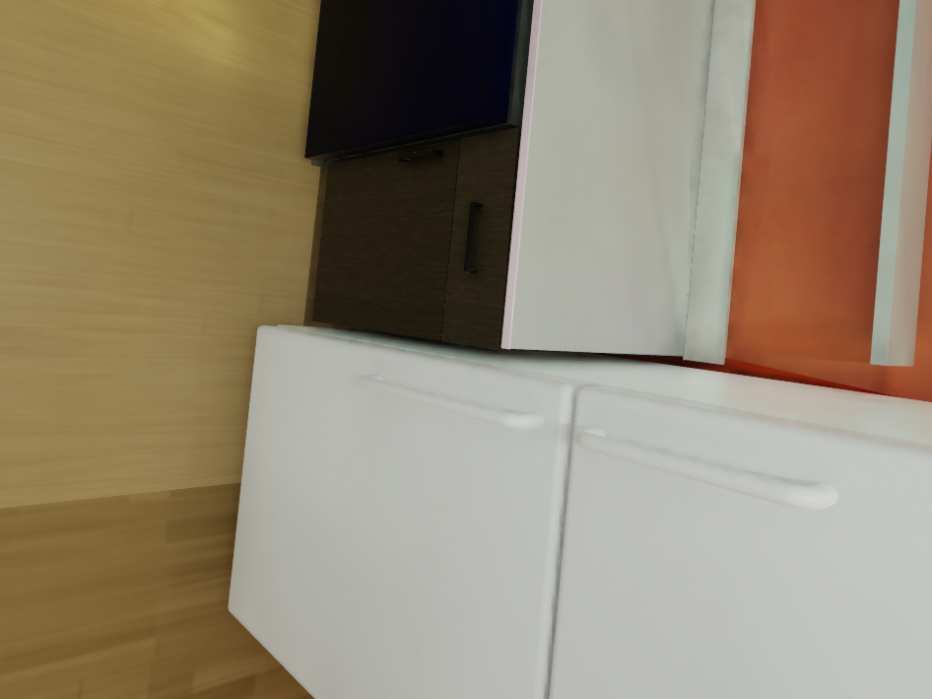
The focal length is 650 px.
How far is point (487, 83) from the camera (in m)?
1.230
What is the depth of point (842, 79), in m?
1.422
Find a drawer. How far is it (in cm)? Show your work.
Position in the image: (481, 155)
Opposite edges: (473, 346), (489, 133)
Span in pixels = sqrt((489 - 473)**2 + (346 - 133)**2) = 214 px
Physical span ~ 41.9 cm
Distance from the camera = focal length * physical span / span in pixels = 650 * 41.9 / 214 = 127.3 cm
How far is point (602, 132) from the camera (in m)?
1.361
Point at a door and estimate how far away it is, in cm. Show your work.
Position in the image: (411, 202)
Opposite edges: (376, 331), (394, 151)
Span in pixels = sqrt((394 - 376)**2 + (331 - 151)**2) = 181 px
Physical span ~ 42.0 cm
Distance from the camera = focal length * physical span / span in pixels = 650 * 42.0 / 181 = 150.8 cm
